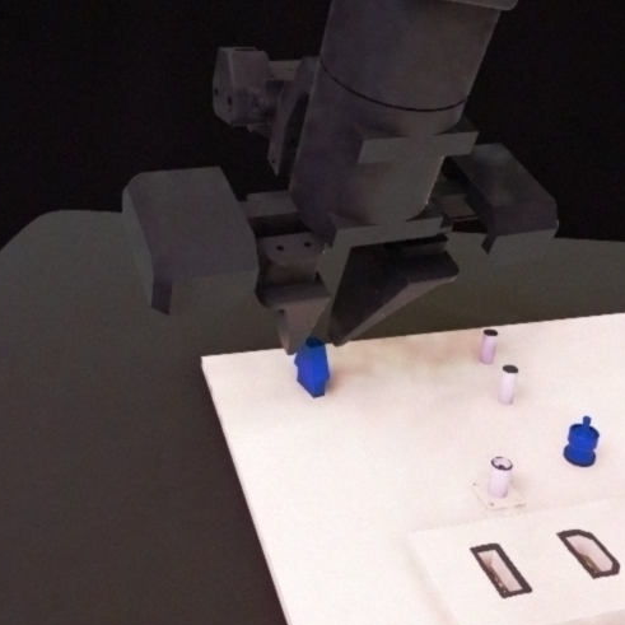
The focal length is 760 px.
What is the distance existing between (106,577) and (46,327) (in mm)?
209

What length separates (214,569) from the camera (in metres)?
0.29

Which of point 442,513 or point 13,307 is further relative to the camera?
point 13,307

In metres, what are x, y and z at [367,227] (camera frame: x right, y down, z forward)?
(0.021, -0.033, 0.293)

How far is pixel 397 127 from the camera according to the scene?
263 millimetres

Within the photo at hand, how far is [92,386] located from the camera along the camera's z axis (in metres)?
0.40

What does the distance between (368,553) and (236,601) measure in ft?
0.17

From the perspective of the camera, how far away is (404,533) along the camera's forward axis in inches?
12.04

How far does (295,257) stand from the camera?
0.976 feet

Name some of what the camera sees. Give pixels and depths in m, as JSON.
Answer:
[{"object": "small blue block", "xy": [316, 354], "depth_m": 0.381}, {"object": "small blue stepped cylinder", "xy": [583, 442], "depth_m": 0.345}]

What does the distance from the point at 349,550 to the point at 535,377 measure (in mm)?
172

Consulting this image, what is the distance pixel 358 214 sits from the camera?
0.29 meters

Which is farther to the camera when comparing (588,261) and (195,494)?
(588,261)

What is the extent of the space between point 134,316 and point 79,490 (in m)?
0.17

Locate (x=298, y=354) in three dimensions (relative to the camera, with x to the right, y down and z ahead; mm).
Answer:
(-7, 21, 392)

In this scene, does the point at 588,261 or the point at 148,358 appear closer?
the point at 148,358

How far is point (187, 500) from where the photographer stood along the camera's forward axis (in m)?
0.33

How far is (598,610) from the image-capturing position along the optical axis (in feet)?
0.88
